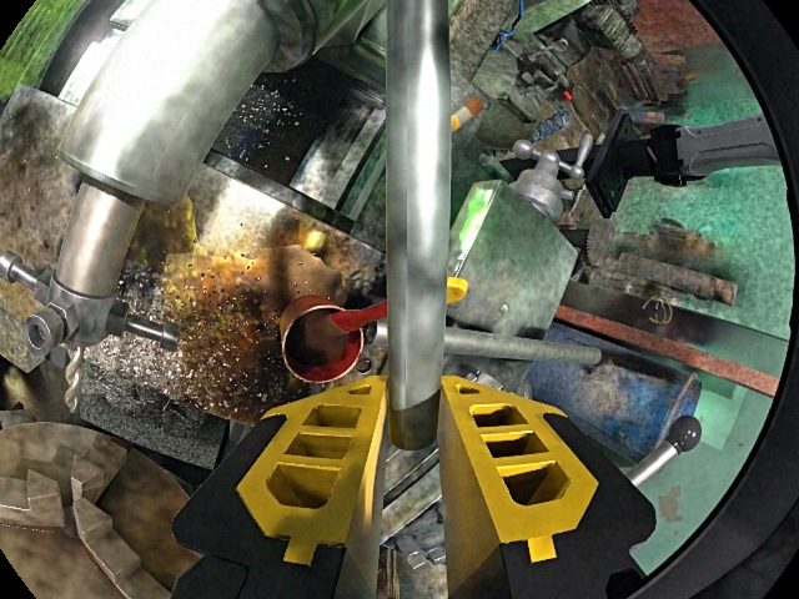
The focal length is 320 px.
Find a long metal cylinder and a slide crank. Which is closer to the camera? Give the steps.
Long metal cylinder: at (410, 129), depth ≈ 5.8 cm
Slide crank: at (538, 194), depth ≈ 27.7 cm
Depths: 5.8 < 27.7
Closer: long metal cylinder
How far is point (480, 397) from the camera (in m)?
0.074
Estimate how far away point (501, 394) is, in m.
0.075
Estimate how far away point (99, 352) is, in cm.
20.5
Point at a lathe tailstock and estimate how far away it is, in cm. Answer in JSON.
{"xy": [220, 43], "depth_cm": 8.3}
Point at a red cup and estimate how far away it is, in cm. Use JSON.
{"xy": [310, 363], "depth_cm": 25.7}
